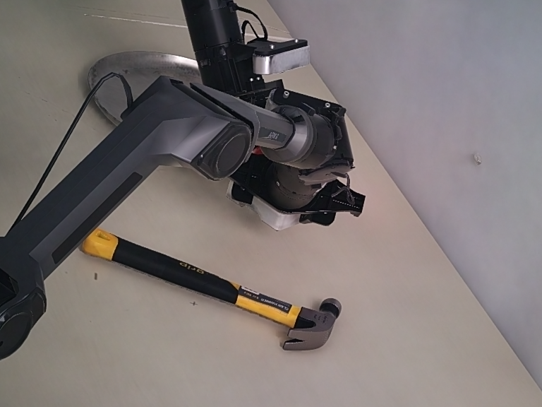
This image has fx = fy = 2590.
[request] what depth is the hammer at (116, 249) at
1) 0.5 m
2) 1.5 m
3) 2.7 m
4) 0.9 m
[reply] 3
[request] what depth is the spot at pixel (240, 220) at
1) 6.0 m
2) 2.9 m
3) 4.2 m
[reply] 2
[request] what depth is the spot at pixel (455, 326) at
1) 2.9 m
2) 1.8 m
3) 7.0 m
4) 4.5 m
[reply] 1
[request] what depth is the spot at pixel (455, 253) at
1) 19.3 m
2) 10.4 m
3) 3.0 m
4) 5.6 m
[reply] 3
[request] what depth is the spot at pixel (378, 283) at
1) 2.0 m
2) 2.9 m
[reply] 2
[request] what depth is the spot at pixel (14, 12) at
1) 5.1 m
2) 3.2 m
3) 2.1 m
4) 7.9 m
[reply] 2
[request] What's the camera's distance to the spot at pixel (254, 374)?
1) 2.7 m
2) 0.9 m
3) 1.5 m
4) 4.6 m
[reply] 1
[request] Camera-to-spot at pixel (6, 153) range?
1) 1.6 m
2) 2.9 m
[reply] 2
